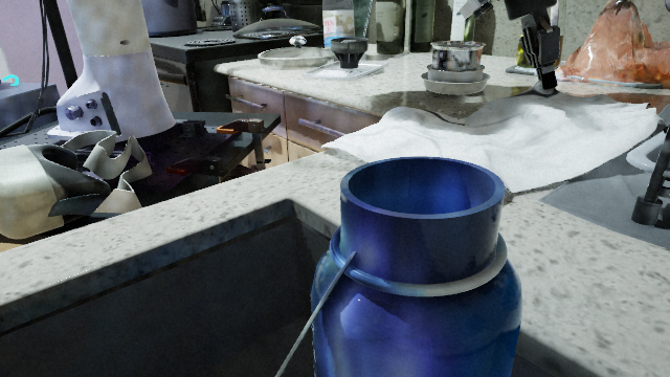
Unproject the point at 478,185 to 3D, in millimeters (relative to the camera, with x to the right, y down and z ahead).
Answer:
(64, -1, 188)

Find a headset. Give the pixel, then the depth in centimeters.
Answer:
(44,174), 52.9 centimeters

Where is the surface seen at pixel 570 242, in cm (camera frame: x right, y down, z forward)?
(19.1, 4.4, 34.6)

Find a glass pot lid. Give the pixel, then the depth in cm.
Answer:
(287, 57), 112.2 cm

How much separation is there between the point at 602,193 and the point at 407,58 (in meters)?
0.92

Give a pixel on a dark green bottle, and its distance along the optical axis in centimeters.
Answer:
(417, 34), 129.7 centimeters

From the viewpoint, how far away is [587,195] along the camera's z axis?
0.42m

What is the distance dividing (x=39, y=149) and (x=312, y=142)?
0.56 meters

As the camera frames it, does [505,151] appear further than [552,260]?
Yes

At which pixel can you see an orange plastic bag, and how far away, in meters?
(631,59), 0.830 meters

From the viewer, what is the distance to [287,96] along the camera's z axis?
41.55 inches

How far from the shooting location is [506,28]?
1.18 metres

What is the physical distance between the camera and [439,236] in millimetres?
152

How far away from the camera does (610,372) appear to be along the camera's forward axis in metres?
0.23

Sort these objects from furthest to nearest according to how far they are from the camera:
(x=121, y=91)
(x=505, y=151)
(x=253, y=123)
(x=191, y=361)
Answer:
1. (x=253, y=123)
2. (x=121, y=91)
3. (x=505, y=151)
4. (x=191, y=361)

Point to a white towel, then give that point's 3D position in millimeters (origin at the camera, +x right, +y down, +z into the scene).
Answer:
(551, 147), at (260, -50, 512)

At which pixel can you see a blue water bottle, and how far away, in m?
[423,257], 0.156 m

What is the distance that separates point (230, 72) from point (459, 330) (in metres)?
1.14

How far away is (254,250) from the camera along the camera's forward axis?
428 mm

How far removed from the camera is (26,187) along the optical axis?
1.679 ft

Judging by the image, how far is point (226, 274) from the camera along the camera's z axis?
0.41 m

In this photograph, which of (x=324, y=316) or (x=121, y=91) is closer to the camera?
(x=324, y=316)

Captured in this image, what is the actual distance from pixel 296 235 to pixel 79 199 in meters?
0.30
